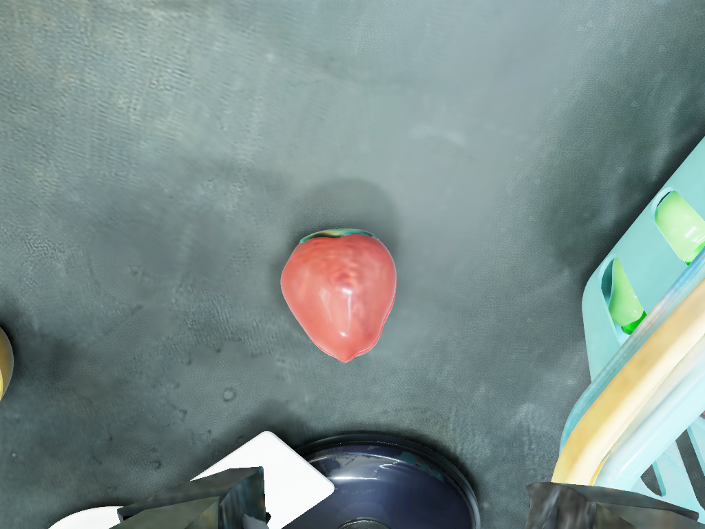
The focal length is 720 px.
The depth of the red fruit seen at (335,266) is 10 inches.
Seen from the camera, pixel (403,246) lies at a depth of 12 inches.
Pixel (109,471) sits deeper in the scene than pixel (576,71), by 3 inches.
